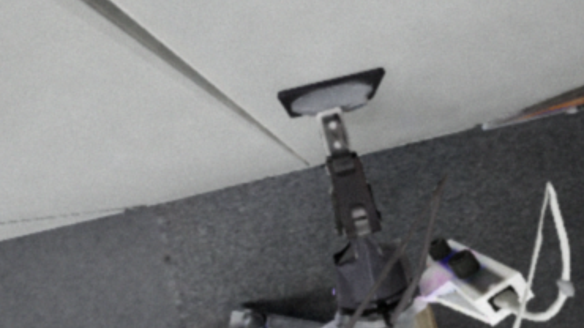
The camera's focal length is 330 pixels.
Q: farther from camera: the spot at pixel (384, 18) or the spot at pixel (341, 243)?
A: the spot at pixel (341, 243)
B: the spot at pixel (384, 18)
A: A: the spot at pixel (341, 243)
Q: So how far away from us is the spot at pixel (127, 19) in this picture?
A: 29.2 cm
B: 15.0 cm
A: B: 15.0 cm
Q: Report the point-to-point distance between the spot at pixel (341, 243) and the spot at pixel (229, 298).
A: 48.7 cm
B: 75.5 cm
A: A: 48.7 cm
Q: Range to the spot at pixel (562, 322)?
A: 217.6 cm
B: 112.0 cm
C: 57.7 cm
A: B: 112.0 cm
